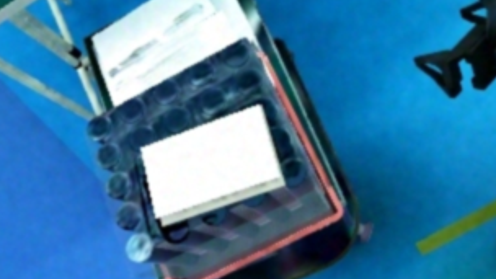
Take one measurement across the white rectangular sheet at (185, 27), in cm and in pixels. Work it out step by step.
Physical size ≈ 35.6 cm
Endpoints: (98, 60), (241, 7)
Size in the image = √((241 - 98)² + (60 - 7)²) = 153 px
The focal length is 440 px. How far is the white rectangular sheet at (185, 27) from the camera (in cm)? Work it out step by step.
Distance = focal length · physical size / size in the image = 440 · 35.6 / 153 = 102.4 cm
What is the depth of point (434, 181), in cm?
137.4
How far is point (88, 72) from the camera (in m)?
1.608
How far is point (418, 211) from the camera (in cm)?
136.8
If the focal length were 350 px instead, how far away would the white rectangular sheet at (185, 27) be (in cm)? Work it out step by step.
Distance = focal length · physical size / size in the image = 350 · 35.6 / 153 = 81.4 cm
